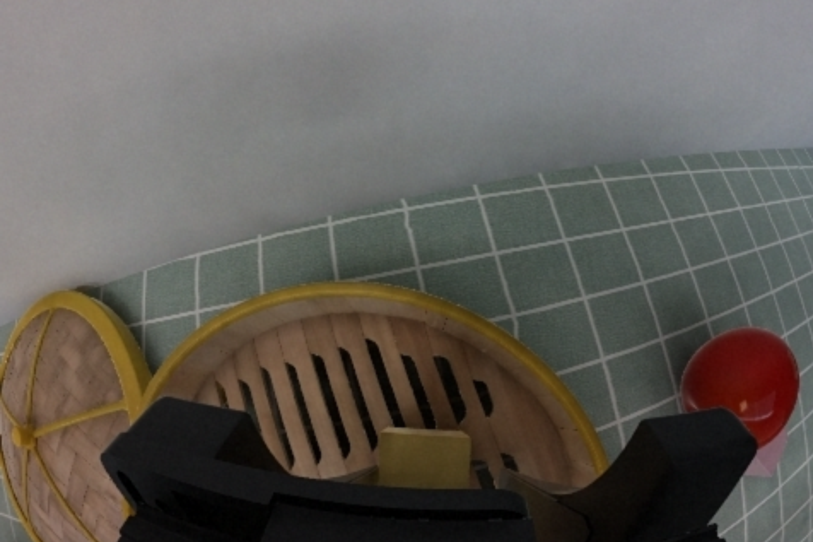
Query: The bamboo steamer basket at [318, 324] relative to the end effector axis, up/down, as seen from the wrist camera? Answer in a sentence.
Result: For the arm to point straight at the bamboo steamer basket at [318, 324], its up/down shift in the gripper's own frame is 4.8 cm up.
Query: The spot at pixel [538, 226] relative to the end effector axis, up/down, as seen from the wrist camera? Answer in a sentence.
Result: For the arm to point straight at the spot at pixel [538, 226], its up/down shift in the gripper's own frame is 8.1 cm up.
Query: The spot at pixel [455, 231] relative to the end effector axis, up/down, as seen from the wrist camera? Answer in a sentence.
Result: For the arm to point straight at the spot at pixel [455, 231], its up/down shift in the gripper's own frame is 7.9 cm up.
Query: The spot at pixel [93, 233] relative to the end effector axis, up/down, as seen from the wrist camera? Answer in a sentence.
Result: For the arm to point straight at the spot at pixel [93, 233], its up/down shift in the gripper's own frame is 10.2 cm up.
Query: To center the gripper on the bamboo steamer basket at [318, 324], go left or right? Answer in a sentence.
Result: Aligning the TCP with the bamboo steamer basket at [318, 324] requires a shift to the left.
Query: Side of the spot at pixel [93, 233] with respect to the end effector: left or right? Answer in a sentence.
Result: To center on the spot at pixel [93, 233], the arm must translate left.
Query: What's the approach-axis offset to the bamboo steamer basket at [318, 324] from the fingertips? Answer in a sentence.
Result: To be level with the bamboo steamer basket at [318, 324], the gripper must still advance 4.9 cm.
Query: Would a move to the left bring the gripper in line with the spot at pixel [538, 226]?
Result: No
